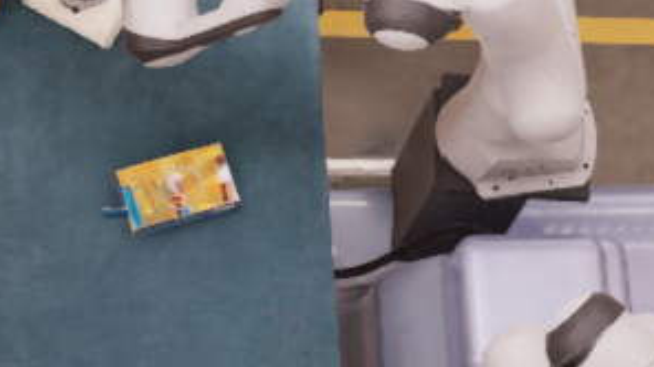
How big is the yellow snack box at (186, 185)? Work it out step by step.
Real span: about 15.3 cm
Edge pixels: (121, 204), (229, 173)
Span in the image = sqrt((229 - 121)^2 + (204 - 173)^2) = 112 px
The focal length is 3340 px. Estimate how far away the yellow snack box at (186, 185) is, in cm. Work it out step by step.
Distance = focal length * real span / span in the image = 3340 * 15.3 / 112 = 456.3 cm
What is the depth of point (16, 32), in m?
4.57
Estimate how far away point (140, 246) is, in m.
4.48
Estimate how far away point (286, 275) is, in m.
4.49
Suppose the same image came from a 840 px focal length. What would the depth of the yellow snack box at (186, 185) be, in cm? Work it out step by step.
Distance = focal length * real span / span in the image = 840 * 15.3 / 112 = 114.8 cm
